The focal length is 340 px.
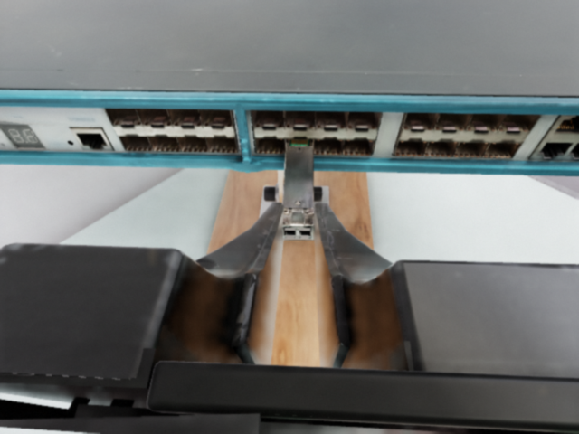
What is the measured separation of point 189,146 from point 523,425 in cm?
17.1

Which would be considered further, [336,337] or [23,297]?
[336,337]

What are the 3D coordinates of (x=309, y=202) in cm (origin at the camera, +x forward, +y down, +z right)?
(14.2, -0.6, 0.8)

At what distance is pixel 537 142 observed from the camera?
159 mm

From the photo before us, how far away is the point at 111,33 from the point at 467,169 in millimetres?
198

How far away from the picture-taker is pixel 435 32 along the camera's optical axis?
17.8 centimetres

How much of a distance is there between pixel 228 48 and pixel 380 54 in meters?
0.075

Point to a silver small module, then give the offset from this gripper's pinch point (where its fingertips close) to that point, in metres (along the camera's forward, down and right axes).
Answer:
(298,150), offset (0.017, -0.024, 0.000)

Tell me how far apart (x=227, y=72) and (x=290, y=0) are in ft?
0.285

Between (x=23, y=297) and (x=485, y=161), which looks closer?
(x=23, y=297)

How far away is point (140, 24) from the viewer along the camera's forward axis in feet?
0.613

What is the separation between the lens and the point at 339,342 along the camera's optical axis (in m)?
0.062

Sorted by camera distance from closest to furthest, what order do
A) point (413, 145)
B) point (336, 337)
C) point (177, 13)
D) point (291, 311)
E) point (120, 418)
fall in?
point (120, 418) < point (336, 337) < point (413, 145) < point (177, 13) < point (291, 311)

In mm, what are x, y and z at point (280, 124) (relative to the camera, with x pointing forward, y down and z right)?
(158, -43, -4)

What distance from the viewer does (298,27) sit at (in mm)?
183

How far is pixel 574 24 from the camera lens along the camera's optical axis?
0.181 metres

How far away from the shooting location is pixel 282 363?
36.2cm

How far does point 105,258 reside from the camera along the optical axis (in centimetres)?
3.5
